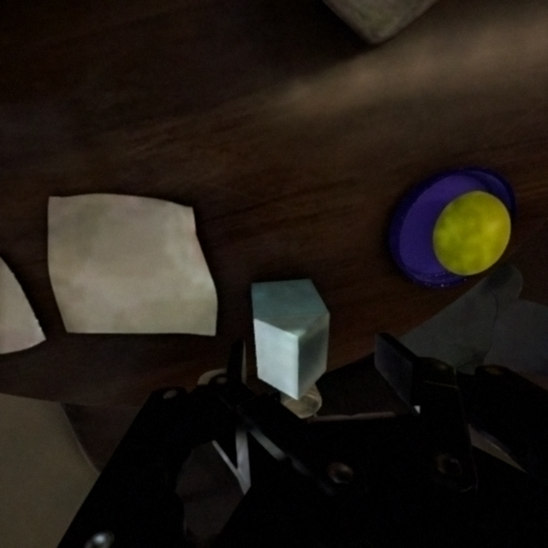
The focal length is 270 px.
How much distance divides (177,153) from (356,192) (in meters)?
0.130

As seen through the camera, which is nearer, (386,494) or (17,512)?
(386,494)

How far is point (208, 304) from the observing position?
0.218m

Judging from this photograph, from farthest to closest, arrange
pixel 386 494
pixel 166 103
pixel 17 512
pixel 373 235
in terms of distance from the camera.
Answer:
pixel 17 512 → pixel 373 235 → pixel 166 103 → pixel 386 494

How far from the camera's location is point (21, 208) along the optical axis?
0.606ft

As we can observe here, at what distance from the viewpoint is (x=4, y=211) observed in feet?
0.604

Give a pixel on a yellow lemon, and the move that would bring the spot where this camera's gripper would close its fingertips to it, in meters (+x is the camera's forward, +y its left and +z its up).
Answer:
[467, 231], offset (0.013, -0.106, 0.072)

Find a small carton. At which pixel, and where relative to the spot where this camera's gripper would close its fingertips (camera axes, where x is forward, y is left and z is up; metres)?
[300, 314], offset (0.014, 0.003, 0.017)

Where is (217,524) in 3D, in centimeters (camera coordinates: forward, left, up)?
(90.1, 18.8, -83.9)

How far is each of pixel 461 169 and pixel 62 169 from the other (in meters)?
0.271

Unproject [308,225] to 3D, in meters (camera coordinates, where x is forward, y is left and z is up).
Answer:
(0.210, -0.027, 0.038)

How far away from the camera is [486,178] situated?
0.654ft

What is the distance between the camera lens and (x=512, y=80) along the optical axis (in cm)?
18.3

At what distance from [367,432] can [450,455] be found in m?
0.022

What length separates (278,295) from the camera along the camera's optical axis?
0.202 m

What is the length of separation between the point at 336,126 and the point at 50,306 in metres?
0.257

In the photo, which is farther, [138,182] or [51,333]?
[51,333]

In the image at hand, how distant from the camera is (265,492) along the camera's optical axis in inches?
2.50

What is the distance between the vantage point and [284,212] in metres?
0.204

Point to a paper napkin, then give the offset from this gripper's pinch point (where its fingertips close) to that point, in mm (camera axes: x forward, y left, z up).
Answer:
(150, 284), offset (44, 116, 36)
